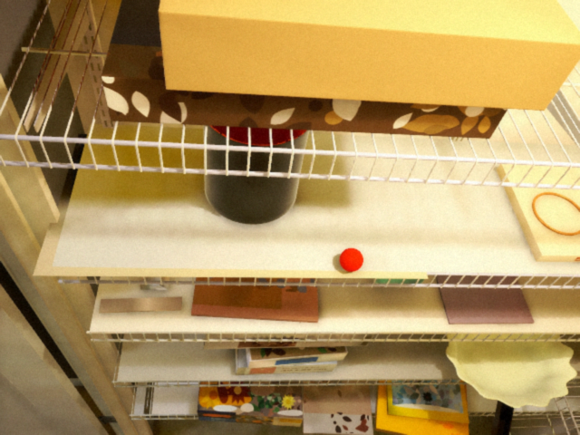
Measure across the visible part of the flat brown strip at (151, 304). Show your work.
Real size ≈ 16.1 cm
Edge pixels: (99, 306), (182, 303)
Apparent size = √((182 - 99)² + (306 - 303)²) = 83 px
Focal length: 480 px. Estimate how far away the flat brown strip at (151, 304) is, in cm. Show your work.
Distance = focal length × real size / apparent size = 480 × 16.1 / 83 = 93.1 cm
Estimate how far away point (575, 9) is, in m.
0.804
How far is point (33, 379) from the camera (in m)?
1.188
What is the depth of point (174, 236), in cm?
79.5
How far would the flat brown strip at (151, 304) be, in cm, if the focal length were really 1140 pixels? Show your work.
Distance = focal length × real size / apparent size = 1140 × 16.1 / 83 = 221.1 cm
